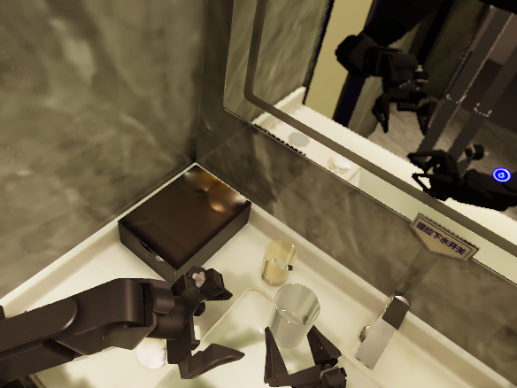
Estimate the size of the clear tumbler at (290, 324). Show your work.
Physical span ≈ 10.1 cm
Endpoints: (283, 348), (303, 285)
Span in the image = √((303 - 283)² + (348 - 285)²) = 66 px
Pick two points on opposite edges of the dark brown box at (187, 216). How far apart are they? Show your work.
Physical span ≈ 26.3 cm
Endpoints: (142, 260), (223, 183)
Span in the image = √((223 - 142)² + (260 - 183)²) = 112 px
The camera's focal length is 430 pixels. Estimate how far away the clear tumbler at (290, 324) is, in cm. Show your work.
Distance from the camera = focal length · physical span / span in the image = 430 · 10.1 / 66 = 65.8 cm
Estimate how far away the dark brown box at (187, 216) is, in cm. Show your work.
Distance from the camera = focal length · physical span / span in the image = 430 · 26.3 / 112 = 101.0 cm
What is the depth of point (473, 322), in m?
0.79
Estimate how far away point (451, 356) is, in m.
0.85
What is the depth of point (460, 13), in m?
0.52
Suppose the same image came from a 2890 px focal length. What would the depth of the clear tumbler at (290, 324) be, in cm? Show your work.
Distance from the camera = focal length · physical span / span in the image = 2890 · 10.1 / 66 = 442.3 cm
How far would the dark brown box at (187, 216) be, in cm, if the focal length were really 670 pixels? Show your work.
Distance from the camera = focal length · physical span / span in the image = 670 · 26.3 / 112 = 157.3 cm
